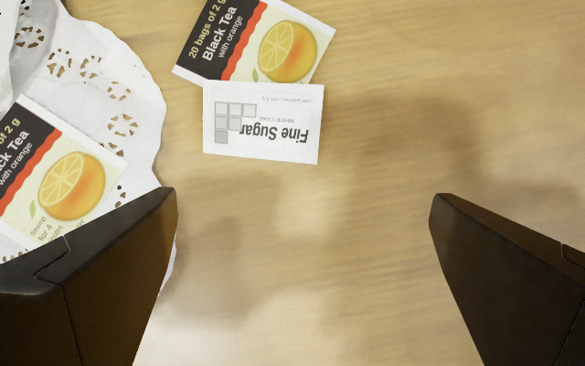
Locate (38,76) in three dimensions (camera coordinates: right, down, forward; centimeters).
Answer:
(-12.1, -5.1, 19.9)

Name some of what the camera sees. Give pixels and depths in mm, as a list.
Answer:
- white paper doily (91, 121): 197 mm
- small white paper packet (253, 130): 196 mm

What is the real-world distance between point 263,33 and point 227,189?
7.9cm

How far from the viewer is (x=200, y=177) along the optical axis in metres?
0.198

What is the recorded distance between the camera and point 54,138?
0.631 feet

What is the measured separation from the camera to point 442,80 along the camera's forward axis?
21.3 cm

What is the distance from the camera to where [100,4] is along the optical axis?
0.683ft

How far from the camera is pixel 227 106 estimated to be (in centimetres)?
19.7

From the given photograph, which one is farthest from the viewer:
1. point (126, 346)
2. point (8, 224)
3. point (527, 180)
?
point (527, 180)

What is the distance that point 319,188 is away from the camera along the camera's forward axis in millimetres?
201

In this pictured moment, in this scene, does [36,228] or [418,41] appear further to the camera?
[418,41]

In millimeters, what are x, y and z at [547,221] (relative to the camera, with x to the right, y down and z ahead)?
(125, 19, 205)

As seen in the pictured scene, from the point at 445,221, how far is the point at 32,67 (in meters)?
0.199

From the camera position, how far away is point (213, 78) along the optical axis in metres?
0.202

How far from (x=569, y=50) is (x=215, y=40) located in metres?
0.184

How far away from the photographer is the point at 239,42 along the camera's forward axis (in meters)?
0.204

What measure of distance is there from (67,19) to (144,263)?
168 mm
